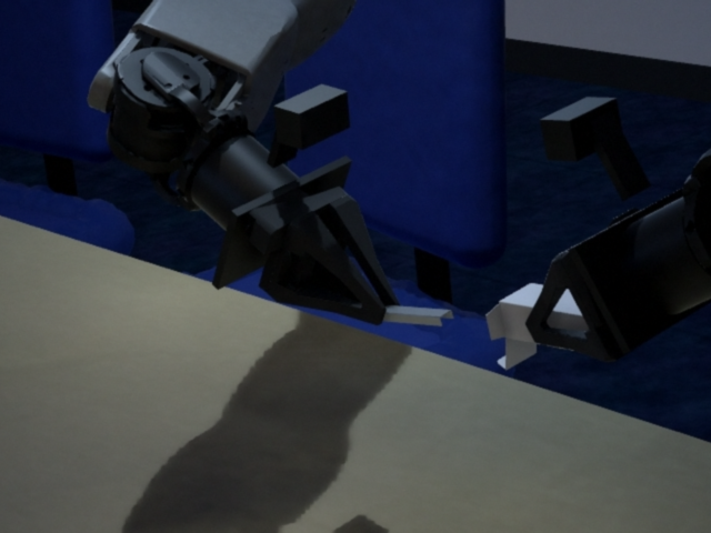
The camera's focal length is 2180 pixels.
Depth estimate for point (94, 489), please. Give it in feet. 5.1 feet
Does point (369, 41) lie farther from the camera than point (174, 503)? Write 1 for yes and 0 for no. 1
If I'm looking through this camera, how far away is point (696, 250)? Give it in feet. 3.8 feet
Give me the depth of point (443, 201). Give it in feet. 8.0 feet
